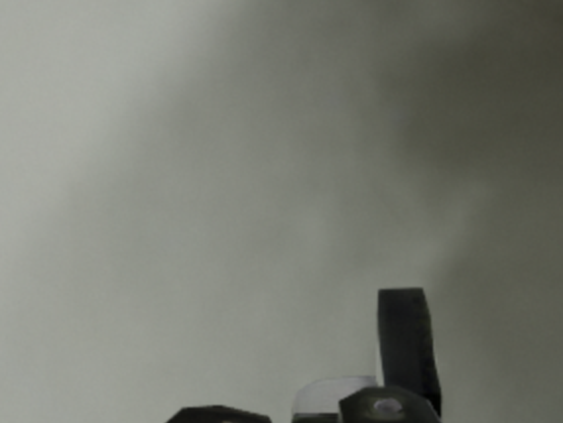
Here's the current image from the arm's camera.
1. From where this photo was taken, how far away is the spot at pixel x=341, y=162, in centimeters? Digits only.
27.9
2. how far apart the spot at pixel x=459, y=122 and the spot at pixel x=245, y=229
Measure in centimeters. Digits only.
6.2
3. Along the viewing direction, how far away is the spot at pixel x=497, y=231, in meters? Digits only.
0.268
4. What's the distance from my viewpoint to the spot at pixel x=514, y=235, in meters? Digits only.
0.267
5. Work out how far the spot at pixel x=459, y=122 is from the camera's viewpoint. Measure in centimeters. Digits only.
27.4
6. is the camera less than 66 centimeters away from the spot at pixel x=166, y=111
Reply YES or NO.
YES
